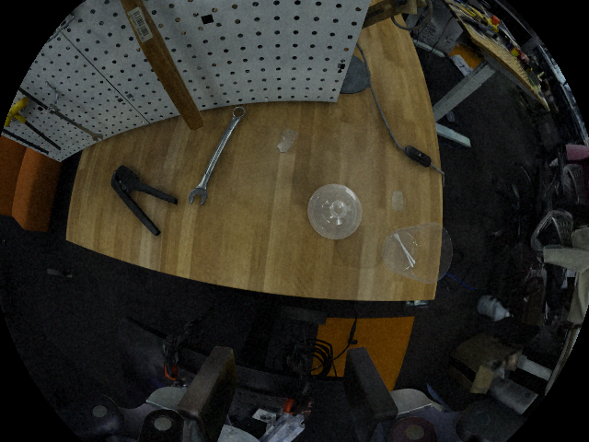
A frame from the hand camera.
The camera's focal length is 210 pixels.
In the plane at right angles to the fingers, the tool must move to align with the clear plastic cup at (426,245) by twenty-three centimetres right and two centimetres up.
For alignment with the power cord at (424,161), the direction of travel is right.
Measured sideways from the fingers, the position of the silver wrench at (235,121) is eleven centimetres left.
To be level with the silver wrench at (235,121), the gripper must still advance twenty-eight centimetres.
Aiming the tool tip at the clear plastic lid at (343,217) without moving forward requires eight centimetres right and seven centimetres up.
Seen from the wrist camera, the power cord at (424,161) sits off the gripper axis vertically, at eighteen centimetres up.
Compared with the fingertips, the hammer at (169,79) sits off to the side by sixteen centimetres left.
